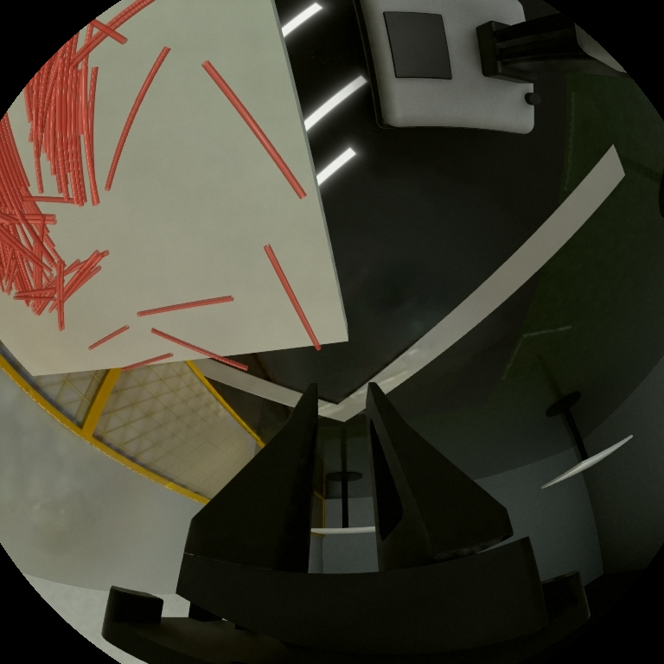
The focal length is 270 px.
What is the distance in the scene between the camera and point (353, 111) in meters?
0.65

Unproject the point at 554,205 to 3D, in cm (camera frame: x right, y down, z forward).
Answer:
(96.0, -54.6, 79.8)

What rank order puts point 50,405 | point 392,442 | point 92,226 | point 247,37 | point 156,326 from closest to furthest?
point 392,442
point 247,37
point 92,226
point 156,326
point 50,405

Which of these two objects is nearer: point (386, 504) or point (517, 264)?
point (386, 504)

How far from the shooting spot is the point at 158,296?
0.23 metres

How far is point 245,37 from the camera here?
9.0cm

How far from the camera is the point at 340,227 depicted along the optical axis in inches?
37.50

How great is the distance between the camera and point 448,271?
107.5 centimetres

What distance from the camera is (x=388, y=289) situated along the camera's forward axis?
1150mm

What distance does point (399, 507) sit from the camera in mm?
83

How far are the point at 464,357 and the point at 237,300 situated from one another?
5.039 ft

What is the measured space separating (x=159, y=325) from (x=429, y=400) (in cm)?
186.6

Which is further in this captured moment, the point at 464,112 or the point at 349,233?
the point at 349,233

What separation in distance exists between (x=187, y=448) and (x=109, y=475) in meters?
0.60

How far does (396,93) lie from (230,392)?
1821mm

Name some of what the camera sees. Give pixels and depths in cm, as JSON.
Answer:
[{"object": "loose red straw", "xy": [265, 142], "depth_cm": 14.3}]

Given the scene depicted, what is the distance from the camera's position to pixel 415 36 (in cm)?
34.3

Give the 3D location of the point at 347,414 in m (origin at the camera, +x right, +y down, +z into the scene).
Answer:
(0.111, 0.608, 1.931)
